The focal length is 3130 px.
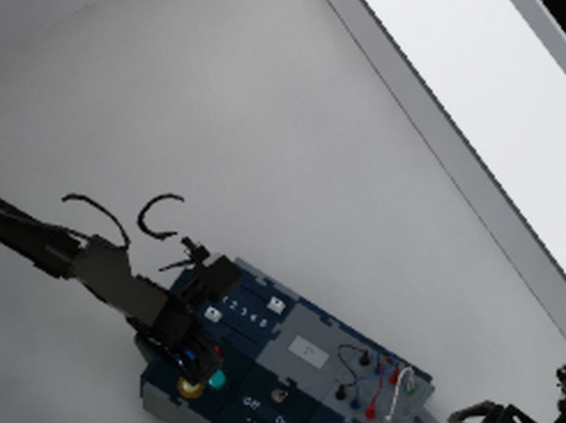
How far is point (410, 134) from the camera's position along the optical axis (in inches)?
166.77

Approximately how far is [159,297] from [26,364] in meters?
0.491

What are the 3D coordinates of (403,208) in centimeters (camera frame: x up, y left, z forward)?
(0.5, -16.2, 419.0)

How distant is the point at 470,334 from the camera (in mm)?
4117

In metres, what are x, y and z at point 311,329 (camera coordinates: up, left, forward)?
(-0.152, -0.037, 4.023)

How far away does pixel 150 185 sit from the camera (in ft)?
13.738

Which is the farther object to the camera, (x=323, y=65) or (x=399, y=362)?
(x=323, y=65)

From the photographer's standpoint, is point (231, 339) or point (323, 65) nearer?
point (231, 339)

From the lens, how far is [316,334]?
402.1 cm

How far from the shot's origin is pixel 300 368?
4.000 m

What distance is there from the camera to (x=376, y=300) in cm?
413.2

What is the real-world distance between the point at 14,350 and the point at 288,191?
1.406ft

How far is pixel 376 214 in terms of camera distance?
4.184 metres

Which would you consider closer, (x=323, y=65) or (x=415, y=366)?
(x=415, y=366)

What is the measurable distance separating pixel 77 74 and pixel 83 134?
9.1 cm

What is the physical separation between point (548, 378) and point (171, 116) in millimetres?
623

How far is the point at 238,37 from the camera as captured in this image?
4286 millimetres

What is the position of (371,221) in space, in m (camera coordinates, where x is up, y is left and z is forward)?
(-0.014, -0.118, 4.179)

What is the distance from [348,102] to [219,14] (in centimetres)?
21.9

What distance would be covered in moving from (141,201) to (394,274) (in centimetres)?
35.2

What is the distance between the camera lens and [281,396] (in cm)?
397.7
